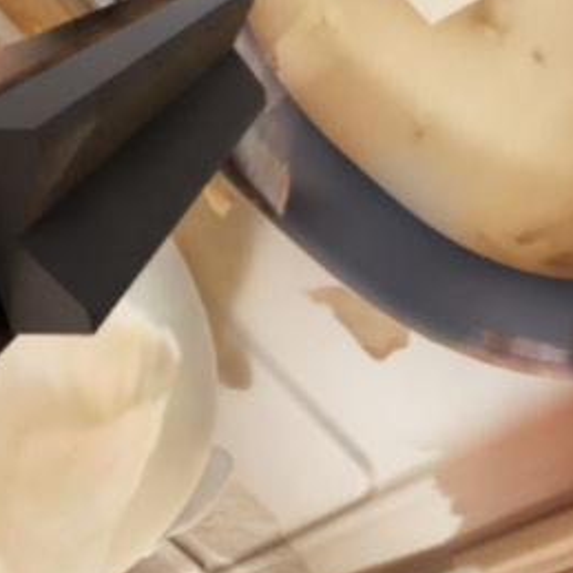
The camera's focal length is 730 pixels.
Does point (264, 147) sit beyond the 5.4 inches mark from the camera? Return a boolean. Answer: True
What's the distance from my viewpoint to point (178, 487) (inches)? Just the number. Answer: 9.3
Where along the depth axis is point (405, 317), counting from the camera (inches)? Just the number. Answer: 8.4
Estimate the camera's range to point (547, 284). (Unit: inches) Just the number. Answer: 9.0
Range to point (512, 71) (inches)? Just the number. Answer: 8.1
Depth reading at point (366, 202) (inches)? Just the number. Answer: 9.2
Say the depth of point (390, 268). (Unit: inches) Just the number. Answer: 8.7
What is the distance between point (390, 268) and point (264, 147), measured point to point (inches)? Just the number. Answer: 2.1
